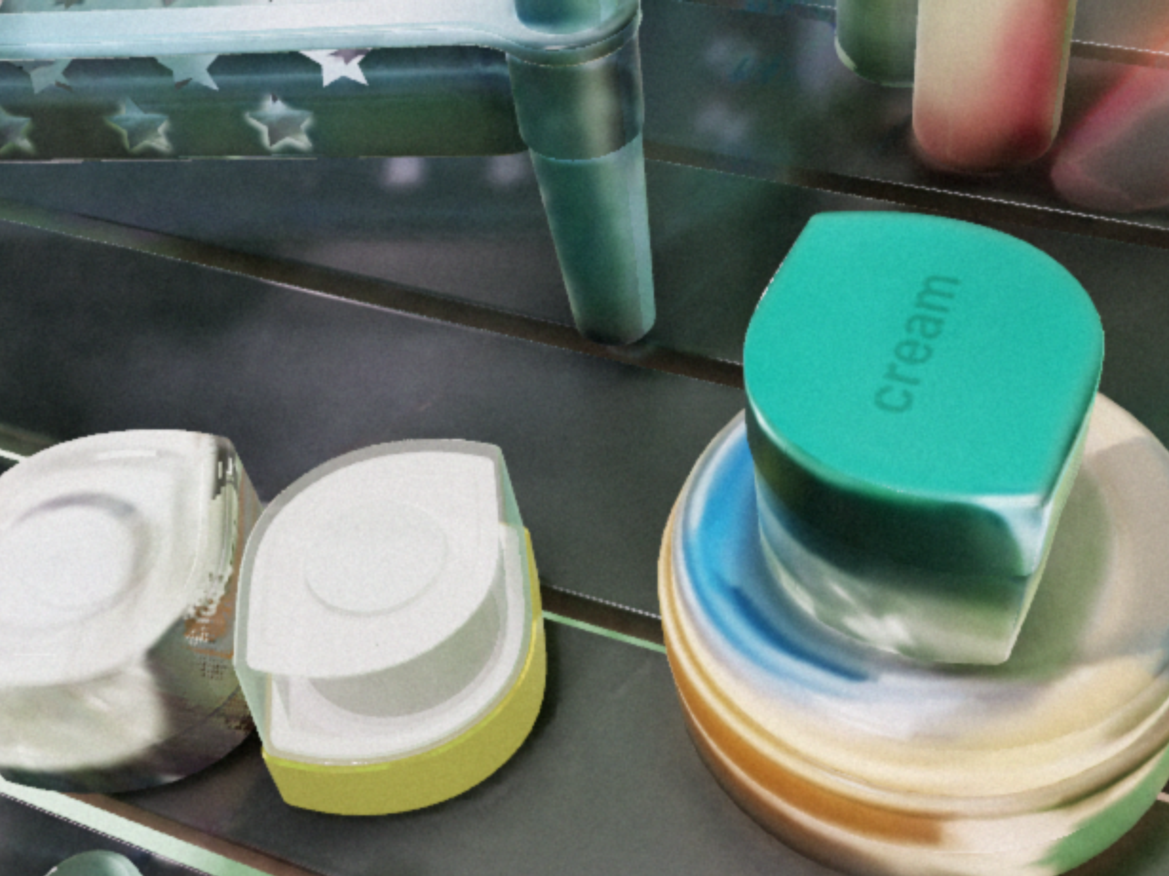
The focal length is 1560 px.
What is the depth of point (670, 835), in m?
0.249
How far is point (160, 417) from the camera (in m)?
0.325
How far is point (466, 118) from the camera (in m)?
0.293
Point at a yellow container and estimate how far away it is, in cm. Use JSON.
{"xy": [508, 721], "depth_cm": 25.4}
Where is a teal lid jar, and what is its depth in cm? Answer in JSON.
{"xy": [894, 593], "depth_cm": 20.7}
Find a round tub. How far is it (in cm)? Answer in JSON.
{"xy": [907, 781], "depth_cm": 21.4}
